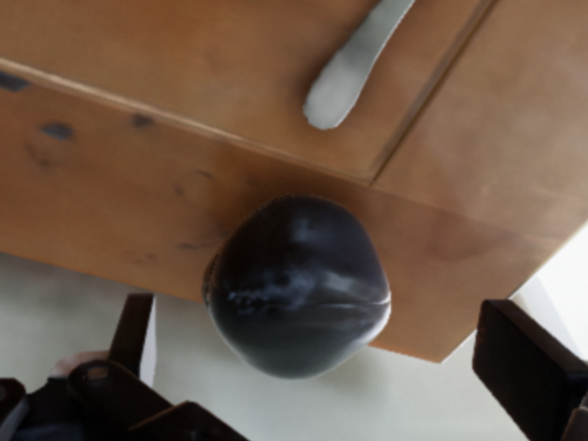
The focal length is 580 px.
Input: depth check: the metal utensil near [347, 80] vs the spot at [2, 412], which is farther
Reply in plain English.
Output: In this photo, of the metal utensil near [347, 80] and the spot at [2, 412], the more distant one is the metal utensil near [347, 80].
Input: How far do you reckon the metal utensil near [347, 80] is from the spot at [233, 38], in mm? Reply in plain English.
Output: Measured point to point, the metal utensil near [347, 80] and the spot at [233, 38] are 36 mm apart.
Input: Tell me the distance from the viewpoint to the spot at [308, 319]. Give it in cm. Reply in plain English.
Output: The estimated depth of the spot at [308, 319] from the camera is 16.6 cm.
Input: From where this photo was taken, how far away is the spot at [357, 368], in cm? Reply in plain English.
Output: The distance between the lens and the spot at [357, 368] is 31.1 cm.
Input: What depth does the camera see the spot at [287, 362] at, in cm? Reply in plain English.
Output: The z-distance from the camera to the spot at [287, 362] is 17.7 cm.
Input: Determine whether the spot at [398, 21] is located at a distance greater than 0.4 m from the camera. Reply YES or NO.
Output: NO
